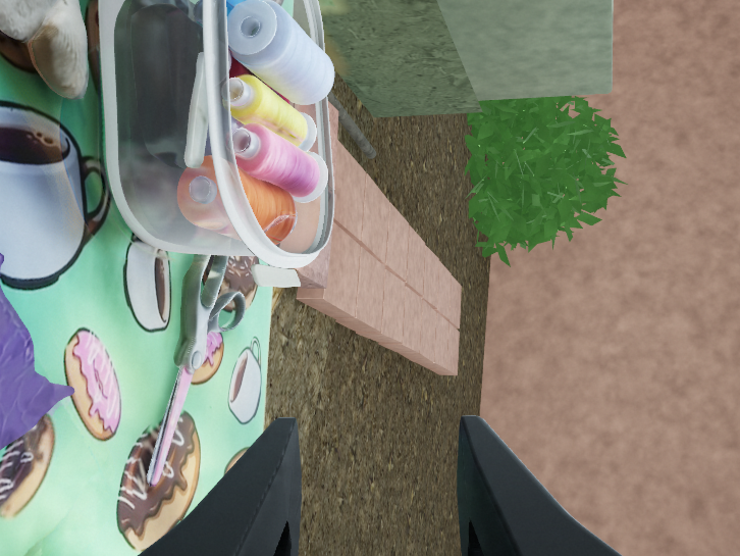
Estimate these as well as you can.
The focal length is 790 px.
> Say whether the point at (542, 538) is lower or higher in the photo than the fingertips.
Lower.
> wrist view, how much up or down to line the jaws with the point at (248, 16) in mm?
Up 12mm.
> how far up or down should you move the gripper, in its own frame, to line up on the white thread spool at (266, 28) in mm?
Up 9mm.
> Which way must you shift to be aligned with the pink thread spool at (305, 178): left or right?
Left.
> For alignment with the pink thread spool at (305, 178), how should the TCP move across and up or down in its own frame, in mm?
Left 33mm, then down 56mm.
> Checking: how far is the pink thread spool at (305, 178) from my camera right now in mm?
About 353mm.
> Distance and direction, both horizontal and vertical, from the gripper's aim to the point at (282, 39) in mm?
Left 40mm, then up 4mm.
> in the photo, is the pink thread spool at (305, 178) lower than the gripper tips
No.
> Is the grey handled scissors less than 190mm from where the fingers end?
No.
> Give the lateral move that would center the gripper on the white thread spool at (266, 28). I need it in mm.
Left 46mm.
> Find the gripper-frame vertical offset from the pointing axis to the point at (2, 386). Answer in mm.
Down 87mm.
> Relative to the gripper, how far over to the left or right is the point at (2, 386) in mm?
Left 129mm.
